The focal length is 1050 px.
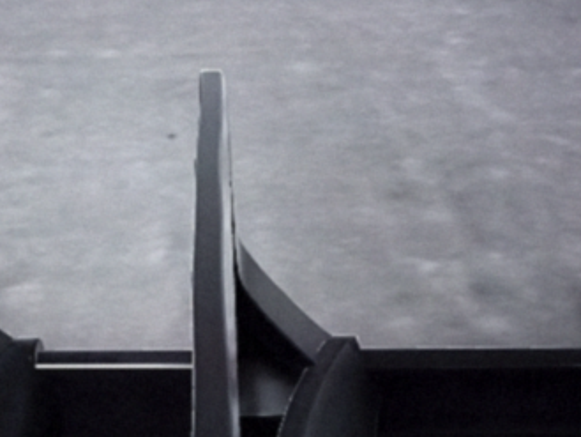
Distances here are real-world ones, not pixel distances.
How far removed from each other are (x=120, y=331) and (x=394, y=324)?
0.203ft

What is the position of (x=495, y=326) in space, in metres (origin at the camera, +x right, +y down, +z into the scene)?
(0.046, 0.024, 0.241)

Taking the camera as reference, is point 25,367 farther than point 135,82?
No

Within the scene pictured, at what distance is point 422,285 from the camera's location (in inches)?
10.05

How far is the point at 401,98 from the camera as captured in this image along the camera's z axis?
36.1cm

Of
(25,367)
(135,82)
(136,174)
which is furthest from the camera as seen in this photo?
(135,82)

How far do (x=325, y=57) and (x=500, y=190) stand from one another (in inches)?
4.54

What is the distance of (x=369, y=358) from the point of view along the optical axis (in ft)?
0.630

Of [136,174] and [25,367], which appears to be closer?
[25,367]

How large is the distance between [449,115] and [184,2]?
152mm

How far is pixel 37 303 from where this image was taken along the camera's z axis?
0.242 m

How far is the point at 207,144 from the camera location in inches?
5.42

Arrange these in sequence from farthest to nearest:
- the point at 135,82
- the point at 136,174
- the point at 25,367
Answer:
the point at 135,82, the point at 136,174, the point at 25,367

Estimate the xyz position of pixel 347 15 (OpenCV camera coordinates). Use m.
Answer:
(0.023, -0.084, 0.439)

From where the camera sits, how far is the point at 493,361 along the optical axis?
0.193 metres

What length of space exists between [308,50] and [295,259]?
0.155m

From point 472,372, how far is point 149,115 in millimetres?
179

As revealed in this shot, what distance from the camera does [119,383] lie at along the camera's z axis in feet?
0.619

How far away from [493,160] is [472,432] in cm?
13.5

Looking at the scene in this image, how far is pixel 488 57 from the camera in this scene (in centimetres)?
39.8

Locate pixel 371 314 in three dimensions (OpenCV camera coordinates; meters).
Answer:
(0.019, 0.022, 0.244)

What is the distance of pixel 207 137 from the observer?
140 millimetres
